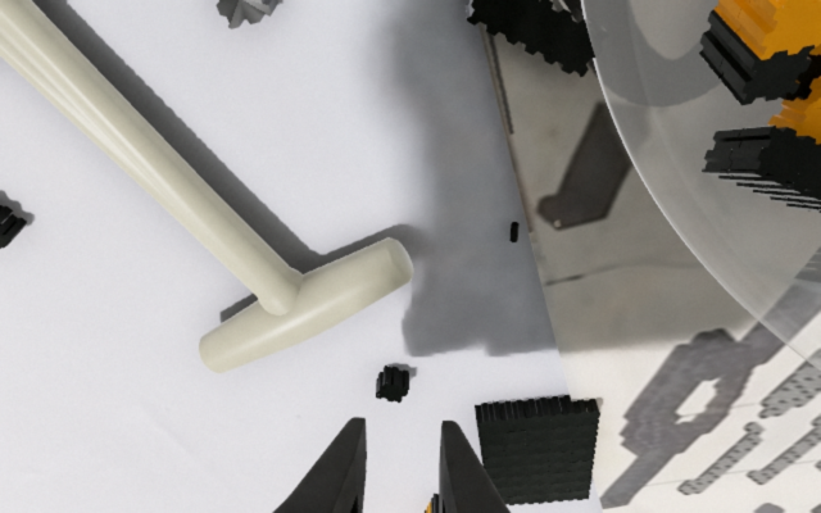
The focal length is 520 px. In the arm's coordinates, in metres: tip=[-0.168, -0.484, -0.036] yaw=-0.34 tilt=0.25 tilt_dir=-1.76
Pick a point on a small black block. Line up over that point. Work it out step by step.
Small black block: at (393, 389)
Spot straight below the gripper: (403, 354)
Error right in the picture ≈ -0.002 m
Error up in the picture ≈ -0.007 m
Picture right, in the arm's axes = (cos(yaw), sin(yaw)) = (cos(-0.34), sin(-0.34)) = (0.943, -0.333)
Picture up, in the arm's axes = (-sin(yaw), cos(yaw)) = (0.333, 0.943)
Move = error right × picture right + error up × picture up = -0.002 × (0.943, -0.333) + (-0.007) × (0.333, 0.943) = (-0.004, -0.006) m
Target = tip + move = (-0.168, -0.484) + (-0.004, -0.006) = (-0.172, -0.490) m
Length of the move = √((-0.004)² + (-0.006)²) = 0.007 m
Lined up before the move (within 0.02 m)? 0.007 < 0.02, so yes
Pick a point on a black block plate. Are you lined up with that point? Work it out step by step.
Black block plate: at (521, 449)
Spot straight below the gripper: (403, 354)
Error right in the picture ≈ 0.035 m
Error up in the picture ≈ -0.035 m
Picture right, in the arm's axes = (cos(yaw), sin(yaw)) = (cos(-0.34), sin(-0.34)) = (0.943, -0.333)
Picture up, in the arm's axes = (-sin(yaw), cos(yaw)) = (0.333, 0.943)
Move = error right × picture right + error up × picture up = 0.035 × (0.943, -0.333) + (-0.035) × (0.333, 0.943) = (0.021, -0.045) m
Target = tip + move = (-0.168, -0.484) + (0.021, -0.045) = (-0.147, -0.529) m
Length of the move = √(0.021² + (-0.045)²) = 0.050 m
Lined up (within 0.02 m)? 0.050 ≥ 0.02, so no
